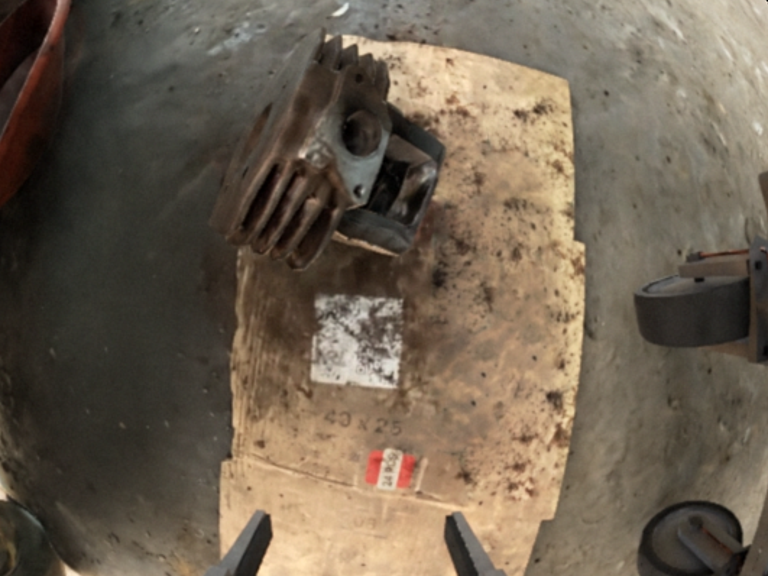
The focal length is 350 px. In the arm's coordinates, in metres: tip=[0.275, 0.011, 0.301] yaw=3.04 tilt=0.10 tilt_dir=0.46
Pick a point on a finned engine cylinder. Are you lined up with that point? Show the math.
Finned engine cylinder: at (297, 149)
Where the gripper would land: (380, 394)
Gap right in the picture: about -0.036 m
Gap up in the picture: about 0.174 m
Picture right, in the arm's axes = (cos(yaw), sin(yaw)) = (cos(3.04), sin(3.04)) = (-0.995, 0.101)
Picture up, in the arm's axes = (-sin(yaw), cos(yaw)) = (-0.101, -0.995)
Move = gap right * picture right + gap up * picture up = -0.036 * (-0.995, 0.101) + 0.174 * (-0.101, -0.995) = (0.018, -0.177) m
Goal = tip + move = (0.275, 0.011) + (0.018, -0.177) = (0.293, -0.166) m
Length of the move = sqrt(0.018^2 + (-0.177)^2) = 0.178 m
Lined up (within 0.02 m)? 0.178 >= 0.02, so no
